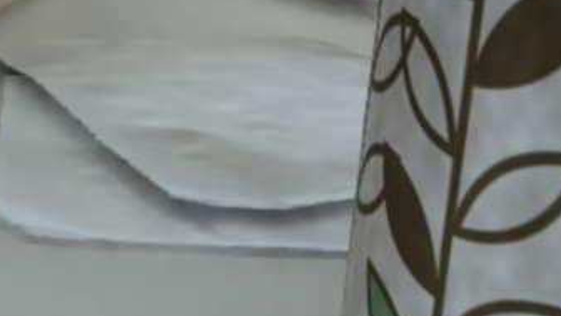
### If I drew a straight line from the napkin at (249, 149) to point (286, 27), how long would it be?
My estimate is 0.151 metres.

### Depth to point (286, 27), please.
The depth is 0.389 metres.

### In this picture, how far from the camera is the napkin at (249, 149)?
Maybe 0.247 metres.

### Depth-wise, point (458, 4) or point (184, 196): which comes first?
point (458, 4)

